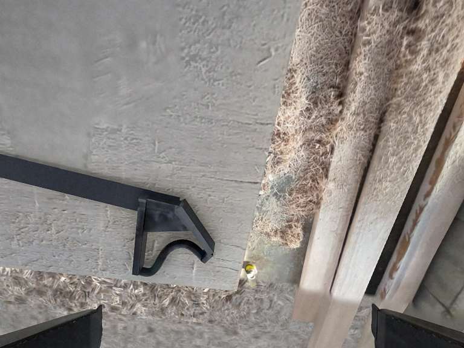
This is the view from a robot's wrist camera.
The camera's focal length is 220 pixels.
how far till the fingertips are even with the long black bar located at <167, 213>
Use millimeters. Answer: 157 millimeters in the pointing direction.
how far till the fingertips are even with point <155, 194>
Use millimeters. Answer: 160 millimeters in the pointing direction.
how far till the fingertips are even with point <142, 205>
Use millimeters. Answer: 150 millimeters in the pointing direction.
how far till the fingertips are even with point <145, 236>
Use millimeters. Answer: 178 millimeters in the pointing direction.
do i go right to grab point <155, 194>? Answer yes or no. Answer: no
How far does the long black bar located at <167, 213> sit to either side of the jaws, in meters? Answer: 0.069 meters to the left.
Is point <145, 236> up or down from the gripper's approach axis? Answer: Go down.
